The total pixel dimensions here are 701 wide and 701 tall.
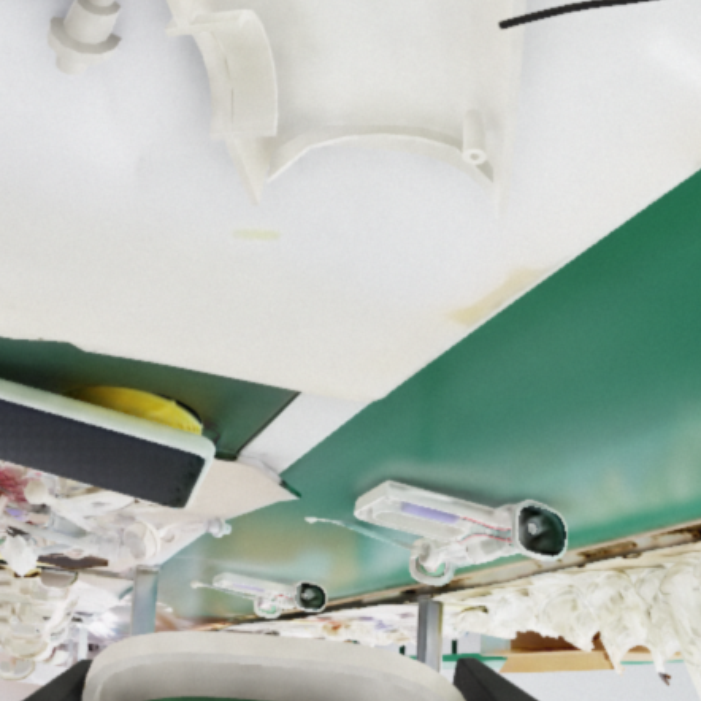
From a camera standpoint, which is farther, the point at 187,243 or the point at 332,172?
the point at 187,243

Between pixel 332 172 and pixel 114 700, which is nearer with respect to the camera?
pixel 114 700

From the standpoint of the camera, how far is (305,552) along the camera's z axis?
0.869 meters

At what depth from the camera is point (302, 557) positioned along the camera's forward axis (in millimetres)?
903

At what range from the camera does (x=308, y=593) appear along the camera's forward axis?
42.67 inches

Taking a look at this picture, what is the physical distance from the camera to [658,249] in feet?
0.847

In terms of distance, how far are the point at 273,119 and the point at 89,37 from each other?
0.045m

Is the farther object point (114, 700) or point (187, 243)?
point (187, 243)

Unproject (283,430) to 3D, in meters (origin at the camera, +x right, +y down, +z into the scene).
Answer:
(-0.037, 0.044, 0.390)

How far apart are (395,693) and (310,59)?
5.14 inches

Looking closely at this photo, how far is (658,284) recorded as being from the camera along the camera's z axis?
11.01 inches

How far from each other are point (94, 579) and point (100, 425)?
819 mm

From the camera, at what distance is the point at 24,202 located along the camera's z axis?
0.656ft

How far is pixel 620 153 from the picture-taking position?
175 millimetres

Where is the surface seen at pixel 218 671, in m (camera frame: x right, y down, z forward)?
(-0.017, 0.041, 0.084)

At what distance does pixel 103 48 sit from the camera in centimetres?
14.3

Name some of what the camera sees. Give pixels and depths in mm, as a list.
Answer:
- white assembly (427,511): 568 mm

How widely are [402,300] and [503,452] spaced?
26.2cm
